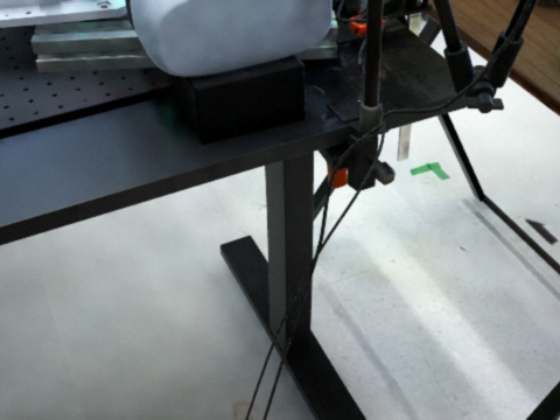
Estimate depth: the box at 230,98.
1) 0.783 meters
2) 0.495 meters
1
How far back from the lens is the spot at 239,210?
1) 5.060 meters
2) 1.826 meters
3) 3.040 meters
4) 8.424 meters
2
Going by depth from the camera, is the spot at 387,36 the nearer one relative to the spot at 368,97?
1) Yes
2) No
2
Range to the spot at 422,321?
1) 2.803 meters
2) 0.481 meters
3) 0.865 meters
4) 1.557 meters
4
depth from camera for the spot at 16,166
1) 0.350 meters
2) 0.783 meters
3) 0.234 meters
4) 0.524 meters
2
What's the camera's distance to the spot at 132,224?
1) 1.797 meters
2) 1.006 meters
1
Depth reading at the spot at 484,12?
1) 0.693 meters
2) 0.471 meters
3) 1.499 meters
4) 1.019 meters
4
